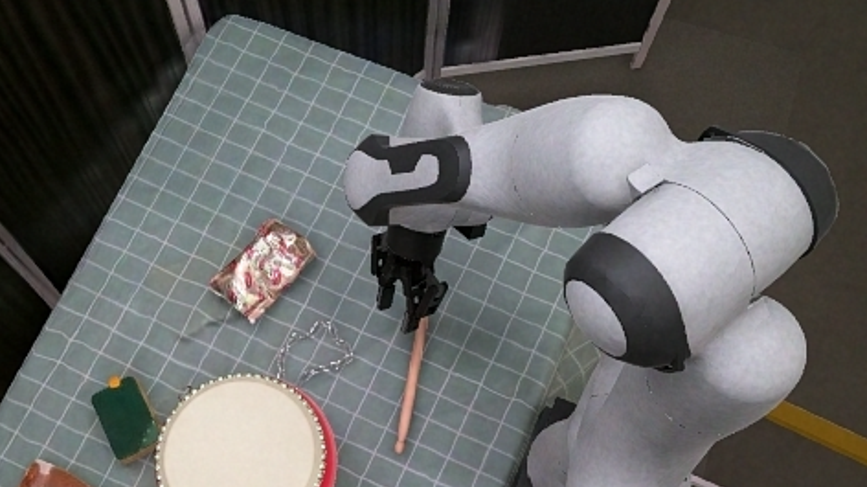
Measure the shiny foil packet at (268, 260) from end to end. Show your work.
Real span ≈ 14.4 cm
Endpoints: (231, 303), (295, 231)
Span in the image = √((295 − 231)² + (303 − 231)²) = 96 px
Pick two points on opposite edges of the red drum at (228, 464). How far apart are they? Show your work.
Real span ≈ 23.5 cm
Endpoints: (154, 464), (336, 464)
Span in the image = 336 − 154 = 182 px
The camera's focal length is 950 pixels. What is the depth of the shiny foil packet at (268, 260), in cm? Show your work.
Depth = focal length × real span ÷ span in the image = 950 × 14.4 ÷ 96 = 142.5 cm
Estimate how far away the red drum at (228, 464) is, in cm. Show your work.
Depth = focal length × real span ÷ span in the image = 950 × 23.5 ÷ 182 = 122.7 cm
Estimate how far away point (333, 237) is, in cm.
144.9
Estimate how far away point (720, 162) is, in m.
0.697
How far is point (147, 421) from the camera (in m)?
1.333
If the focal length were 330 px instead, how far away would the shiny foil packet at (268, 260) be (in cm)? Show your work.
Depth = focal length × real span ÷ span in the image = 330 × 14.4 ÷ 96 = 49.5 cm
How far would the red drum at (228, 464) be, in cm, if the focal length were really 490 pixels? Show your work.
Depth = focal length × real span ÷ span in the image = 490 × 23.5 ÷ 182 = 63.3 cm
